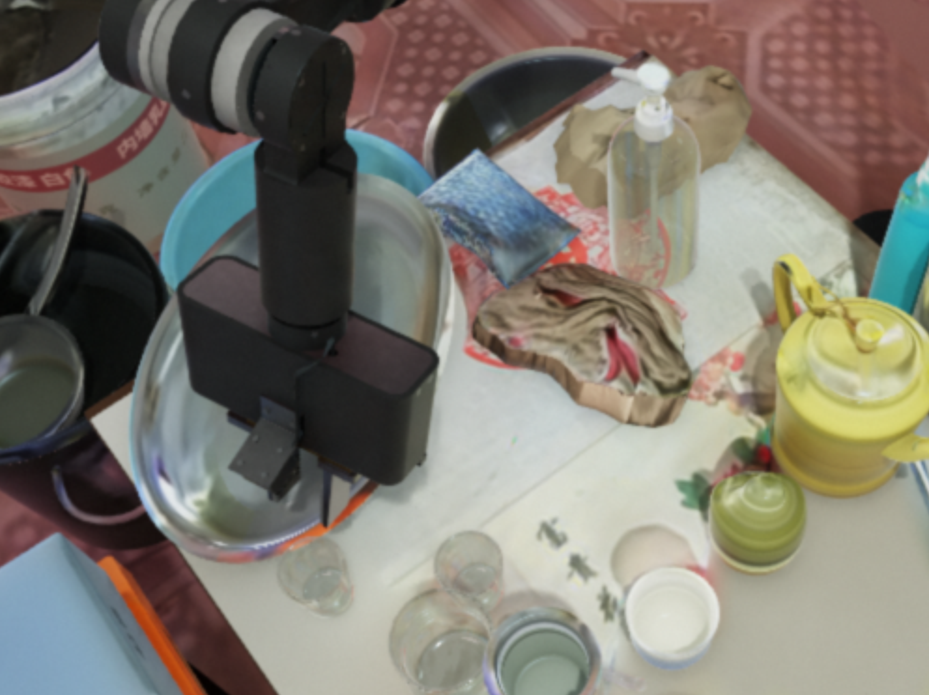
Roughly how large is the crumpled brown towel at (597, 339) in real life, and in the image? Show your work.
Real span ≈ 18.7 cm
Edges: (490, 293), (694, 381)
Span in pixels = √((694 − 490)² + (381 − 293)²) = 222 px
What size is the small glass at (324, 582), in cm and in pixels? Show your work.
Real span ≈ 6.3 cm
Edges: (289, 547), (349, 607)
Span in pixels = √((349 − 289)² + (607 − 547)²) = 85 px
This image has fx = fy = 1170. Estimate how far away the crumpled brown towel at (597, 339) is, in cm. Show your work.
Distance = focal length × real span / span in pixels = 1170 × 18.7 / 222 = 98.6 cm
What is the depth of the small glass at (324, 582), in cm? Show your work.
Distance = focal length × real span / span in pixels = 1170 × 6.3 / 85 = 86.7 cm
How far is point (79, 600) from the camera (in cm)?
77.4
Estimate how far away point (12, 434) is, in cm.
126.3
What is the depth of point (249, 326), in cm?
62.5
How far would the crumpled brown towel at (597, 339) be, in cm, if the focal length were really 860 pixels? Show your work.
Distance = focal length × real span / span in pixels = 860 × 18.7 / 222 = 72.4 cm
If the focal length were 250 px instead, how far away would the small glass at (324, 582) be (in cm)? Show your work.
Distance = focal length × real span / span in pixels = 250 × 6.3 / 85 = 18.5 cm
